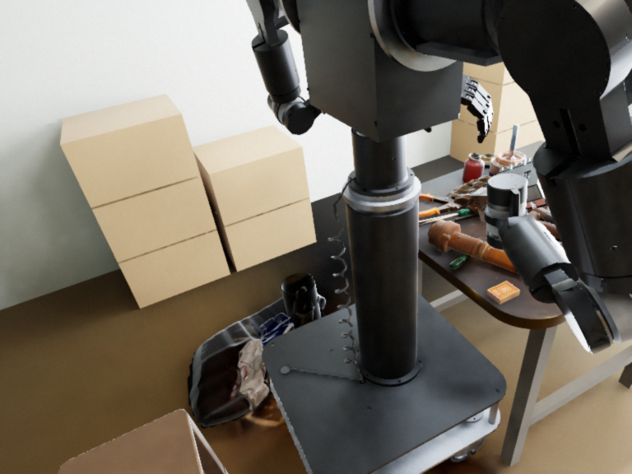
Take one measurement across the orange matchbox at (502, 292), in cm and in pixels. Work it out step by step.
Real span ≈ 6.2 cm
Opposite edges: (491, 298), (514, 286)
Span in the image = √((514 - 491)² + (298 - 286)²) = 26 px
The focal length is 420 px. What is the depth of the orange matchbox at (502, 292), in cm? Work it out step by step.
Distance from the camera = focal length · real span / span in the image = 420 · 6.2 / 26 = 100.2 cm
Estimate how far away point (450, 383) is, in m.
1.203
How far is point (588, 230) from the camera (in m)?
0.452
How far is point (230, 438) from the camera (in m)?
1.572
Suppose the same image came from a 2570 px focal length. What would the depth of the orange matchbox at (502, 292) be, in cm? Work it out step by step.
Distance from the camera = focal length · real span / span in the image = 2570 · 6.2 / 26 = 612.8 cm
